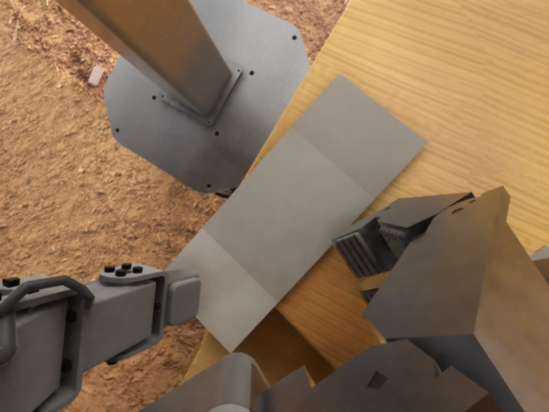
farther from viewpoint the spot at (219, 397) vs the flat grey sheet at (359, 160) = The flat grey sheet at (359, 160)
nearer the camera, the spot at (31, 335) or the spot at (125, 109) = The spot at (31, 335)
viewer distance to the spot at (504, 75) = 153 mm
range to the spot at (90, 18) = 422 mm
